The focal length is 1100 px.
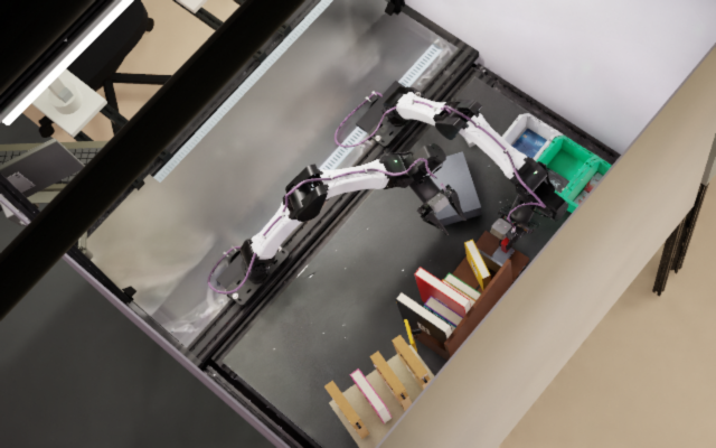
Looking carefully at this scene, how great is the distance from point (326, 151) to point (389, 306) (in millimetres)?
516

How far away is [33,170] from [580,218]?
130.6cm

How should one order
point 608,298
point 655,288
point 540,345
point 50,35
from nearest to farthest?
point 50,35 → point 540,345 → point 608,298 → point 655,288

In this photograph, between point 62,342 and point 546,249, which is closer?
point 546,249

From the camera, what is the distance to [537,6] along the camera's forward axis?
2.797 metres

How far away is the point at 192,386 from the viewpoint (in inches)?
151.22

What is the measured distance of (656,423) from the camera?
11.650ft

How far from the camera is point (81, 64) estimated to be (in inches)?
152.07

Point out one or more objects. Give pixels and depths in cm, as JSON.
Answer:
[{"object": "book", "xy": [471, 255], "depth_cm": 287.8}, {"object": "black volume", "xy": [421, 313], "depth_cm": 274.3}, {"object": "red volume", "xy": [449, 298], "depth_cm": 275.2}]

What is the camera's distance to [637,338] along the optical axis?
366.9 cm

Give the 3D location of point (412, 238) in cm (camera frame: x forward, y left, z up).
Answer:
(306.6, -15.1, -3.9)

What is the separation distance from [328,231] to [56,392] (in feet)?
4.537

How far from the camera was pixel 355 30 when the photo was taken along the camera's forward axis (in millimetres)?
3357

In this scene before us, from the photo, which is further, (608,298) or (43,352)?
(43,352)

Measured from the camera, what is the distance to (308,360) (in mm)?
2973

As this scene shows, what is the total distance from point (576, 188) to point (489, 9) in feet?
1.778

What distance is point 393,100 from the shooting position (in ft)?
10.016

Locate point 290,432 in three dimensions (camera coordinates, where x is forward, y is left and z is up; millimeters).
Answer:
(2990, 184, -566)
